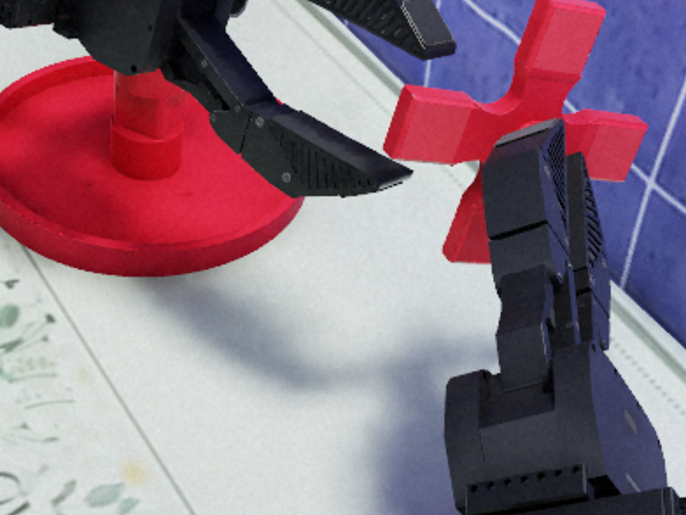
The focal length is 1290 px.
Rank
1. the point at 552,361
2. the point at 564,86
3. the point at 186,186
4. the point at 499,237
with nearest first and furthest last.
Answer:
the point at 552,361 → the point at 499,237 → the point at 564,86 → the point at 186,186

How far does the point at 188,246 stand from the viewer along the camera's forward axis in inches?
27.89

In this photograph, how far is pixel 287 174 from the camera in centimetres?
58.5

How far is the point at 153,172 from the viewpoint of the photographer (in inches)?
30.07

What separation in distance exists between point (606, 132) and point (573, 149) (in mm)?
17

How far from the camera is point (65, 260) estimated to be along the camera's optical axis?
71.2 centimetres

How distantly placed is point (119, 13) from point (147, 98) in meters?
0.138

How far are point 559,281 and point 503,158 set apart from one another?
0.064 meters

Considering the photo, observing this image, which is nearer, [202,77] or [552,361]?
[552,361]

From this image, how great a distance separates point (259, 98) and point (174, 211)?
165 millimetres

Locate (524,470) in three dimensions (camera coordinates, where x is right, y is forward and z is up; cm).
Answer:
(6.0, 42.6, -7.0)

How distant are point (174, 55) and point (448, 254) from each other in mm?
161

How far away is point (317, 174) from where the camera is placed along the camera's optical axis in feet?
1.893

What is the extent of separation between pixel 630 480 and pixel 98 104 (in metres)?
0.491

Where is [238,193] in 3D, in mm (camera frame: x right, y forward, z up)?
(-62, 771, 38)

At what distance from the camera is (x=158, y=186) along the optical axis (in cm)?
76.5

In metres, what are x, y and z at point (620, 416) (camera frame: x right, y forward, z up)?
(0.096, 0.445, -0.055)

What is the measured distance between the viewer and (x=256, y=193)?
2.536 feet

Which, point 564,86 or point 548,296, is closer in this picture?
point 548,296

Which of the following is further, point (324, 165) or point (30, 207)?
point (30, 207)

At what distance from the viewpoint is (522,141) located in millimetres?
529

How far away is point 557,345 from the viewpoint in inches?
18.72

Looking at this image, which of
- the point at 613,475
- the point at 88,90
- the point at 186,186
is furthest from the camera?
the point at 88,90
